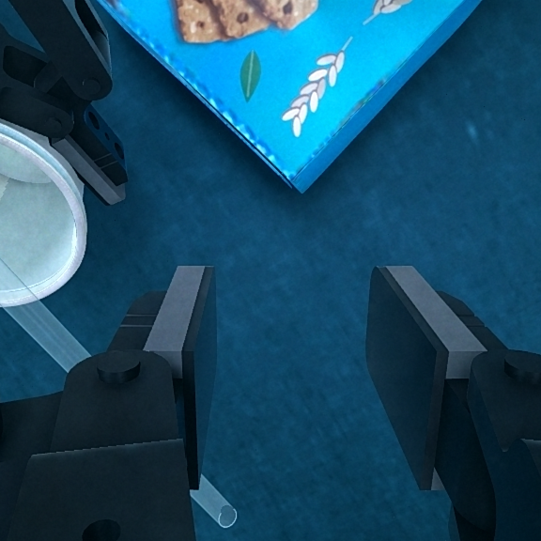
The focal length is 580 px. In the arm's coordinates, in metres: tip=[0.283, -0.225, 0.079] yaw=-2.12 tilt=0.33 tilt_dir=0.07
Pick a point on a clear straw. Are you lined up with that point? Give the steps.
Clear straw: at (21, 302)
Spot straight below the gripper: (336, 266)
Error right in the picture ≈ -0.101 m
Error up in the picture ≈ -0.008 m
Picture right, in the arm's axes = (cos(yaw), sin(yaw)) = (cos(-2.12), sin(-2.12)) = (-0.522, -0.853)
Picture up, in the arm's axes = (-sin(yaw), cos(yaw)) = (0.853, -0.522)
Move = error right * picture right + error up * picture up = -0.101 * (-0.522, -0.853) + (-0.008) * (0.853, -0.522) = (0.046, 0.090) m
New position = tip + move = (0.283, -0.225) + (0.046, 0.090) = (0.329, -0.135) m
Distance to move = sqrt(0.046^2 + 0.090^2) = 0.101 m
Lined up (within 0.02 m)? 0.101 >= 0.02, so no
